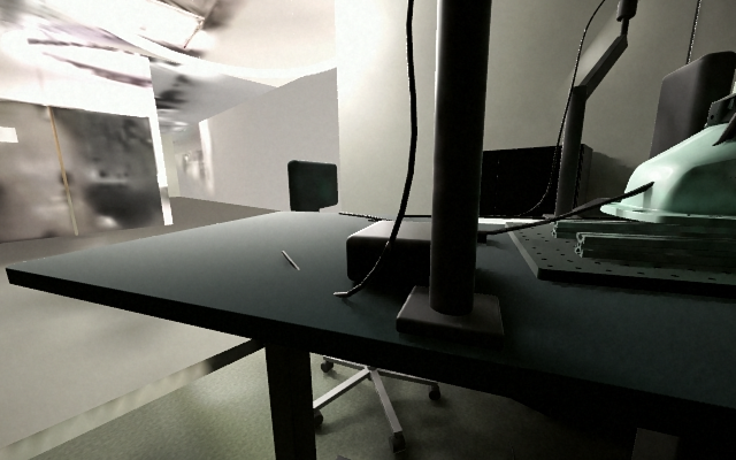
What distance is the spot at pixel <552, 353> from the camera at?
Answer: ~6.7 inches
What distance is the spot at pixel <342, 322> from the camera at?
Answer: ~8.3 inches
What distance is the spot at pixel <252, 303> from the camera at?
Answer: ~9.7 inches
What distance is the spot at pixel <466, 319> from the camera at?
Answer: ~7.5 inches
What distance is the spot at pixel <597, 186> from the camera at?
Answer: ~49.7 inches
